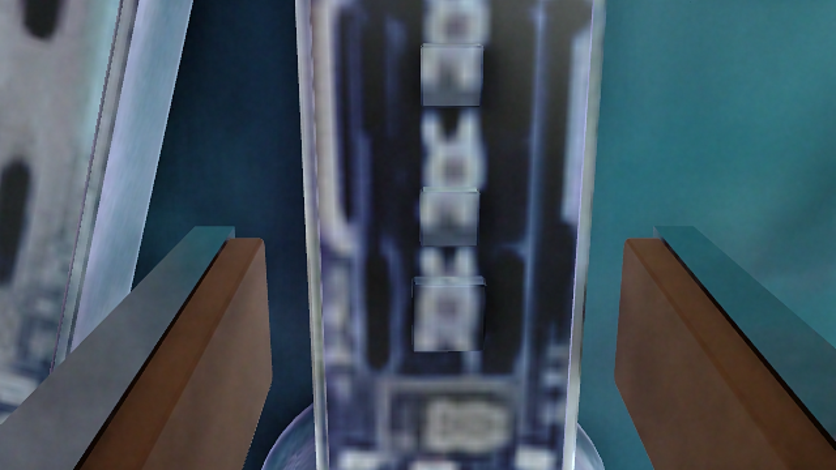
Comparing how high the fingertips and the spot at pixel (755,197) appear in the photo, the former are lower.
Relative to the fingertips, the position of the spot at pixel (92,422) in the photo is lower.
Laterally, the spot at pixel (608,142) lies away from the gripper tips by 2.1 cm to the right.
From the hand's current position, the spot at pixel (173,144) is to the left.
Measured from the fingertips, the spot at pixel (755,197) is 5.2 cm away.
